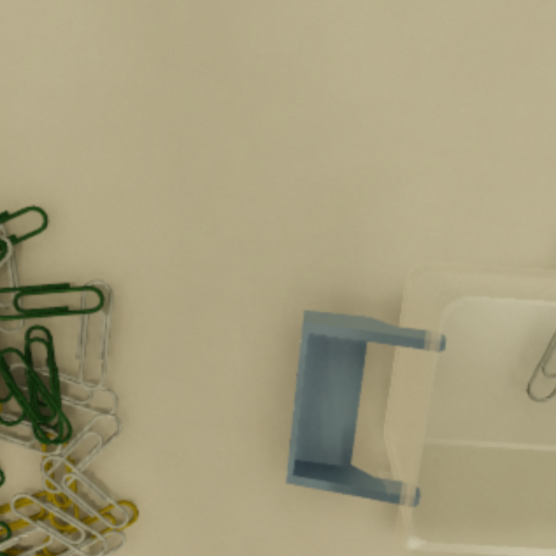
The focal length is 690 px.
<question>If you stretched a string from the surface at (x=20, y=299) straight to the surface at (x=83, y=474), how long would it be in inches? Return JSON.</question>
<answer>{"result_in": 2.0}</answer>
<question>i need the depth for the surface at (x=104, y=285)
Measure in inches. Return JSON.</question>
<answer>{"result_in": 6.4}</answer>
<question>Find the depth of the surface at (x=20, y=299). Measure in inches. Return JSON.</question>
<answer>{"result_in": 6.4}</answer>
<question>I'd like the distance from the camera to the surface at (x=348, y=413). Measure in inches. Return JSON.</question>
<answer>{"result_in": 5.9}</answer>
<question>what is distance of the surface at (x=83, y=474) to the camera
Measure in inches. Return JSON.</question>
<answer>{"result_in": 7.0}</answer>
<question>Quick one: depth of the surface at (x=6, y=306) in inches? Return JSON.</question>
<answer>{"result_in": 6.4}</answer>
